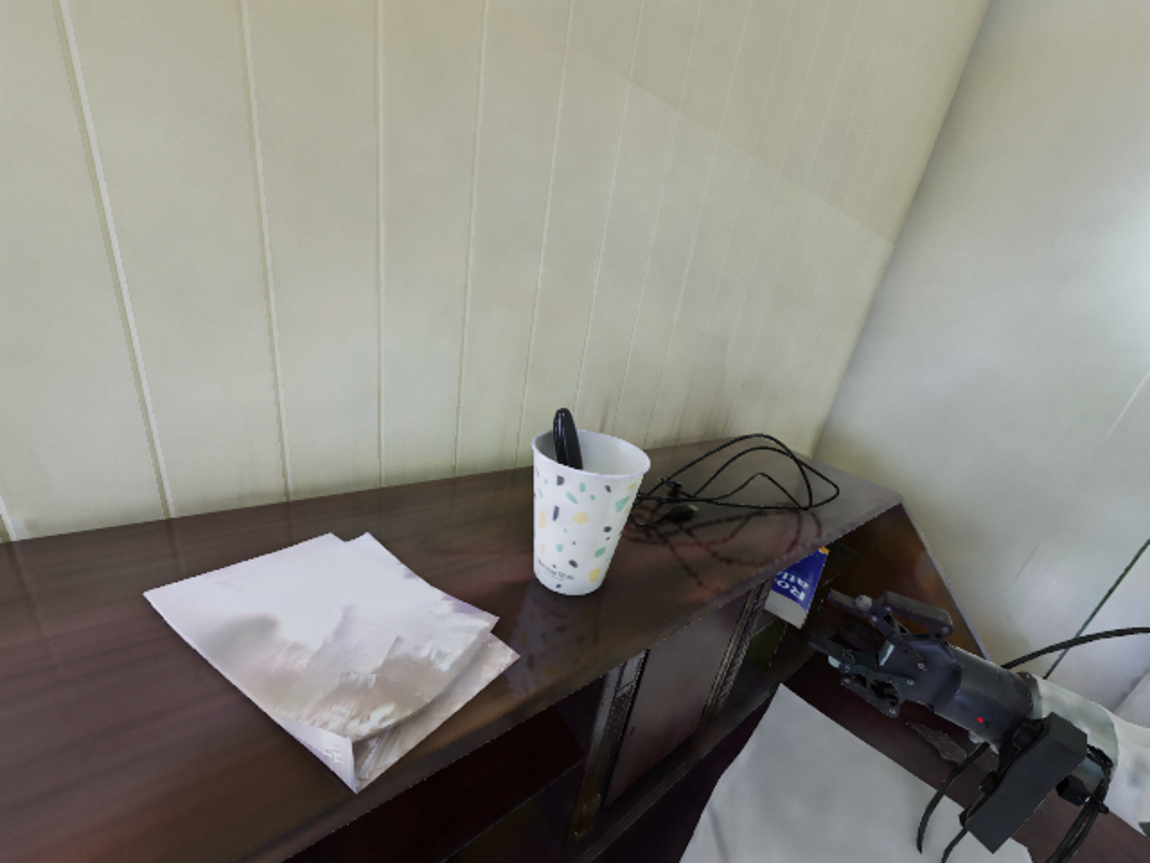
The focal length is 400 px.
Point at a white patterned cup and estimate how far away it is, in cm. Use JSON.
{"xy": [570, 547], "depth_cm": 28.9}
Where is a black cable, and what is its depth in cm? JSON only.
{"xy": [676, 509], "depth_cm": 45.0}
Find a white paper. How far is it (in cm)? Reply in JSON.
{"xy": [304, 615], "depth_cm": 25.0}
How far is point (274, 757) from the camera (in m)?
0.182
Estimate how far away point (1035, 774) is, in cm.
32.5
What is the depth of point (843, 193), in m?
0.753
